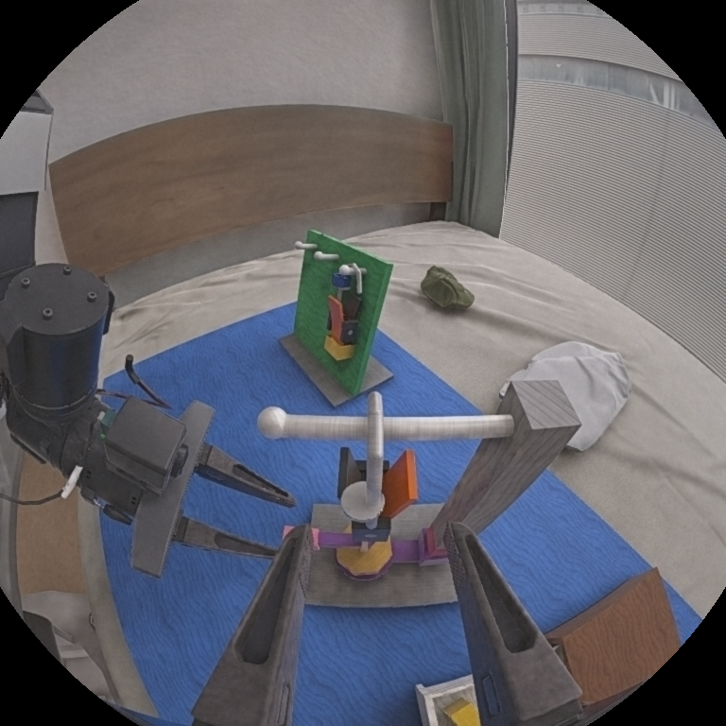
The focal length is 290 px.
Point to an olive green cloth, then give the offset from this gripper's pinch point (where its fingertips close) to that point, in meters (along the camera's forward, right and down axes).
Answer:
(446, 285), offset (0.482, 0.166, -0.222)

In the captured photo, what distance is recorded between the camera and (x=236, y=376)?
0.420 m

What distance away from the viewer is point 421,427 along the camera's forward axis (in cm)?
9.1

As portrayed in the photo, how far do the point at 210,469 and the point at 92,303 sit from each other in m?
0.126

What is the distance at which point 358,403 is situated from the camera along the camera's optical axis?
0.384 m

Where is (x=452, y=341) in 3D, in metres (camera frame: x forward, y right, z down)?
(0.523, 0.164, -0.039)

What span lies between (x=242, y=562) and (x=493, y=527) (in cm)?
25.4

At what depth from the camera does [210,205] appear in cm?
70.8

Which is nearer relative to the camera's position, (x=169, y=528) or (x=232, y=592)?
(x=169, y=528)

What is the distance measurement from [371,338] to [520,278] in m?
0.671

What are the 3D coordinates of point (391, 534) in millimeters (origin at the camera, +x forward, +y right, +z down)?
(237, 26, 157)

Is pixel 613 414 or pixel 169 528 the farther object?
pixel 613 414

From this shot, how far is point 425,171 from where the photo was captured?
1065mm

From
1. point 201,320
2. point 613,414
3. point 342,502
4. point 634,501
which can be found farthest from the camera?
point 201,320

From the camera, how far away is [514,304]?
0.617m

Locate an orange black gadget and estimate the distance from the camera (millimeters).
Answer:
[348,329], 330 millimeters

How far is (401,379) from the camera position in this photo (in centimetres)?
41.9

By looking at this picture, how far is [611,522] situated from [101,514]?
2.110ft

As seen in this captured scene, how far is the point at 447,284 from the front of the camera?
576 millimetres
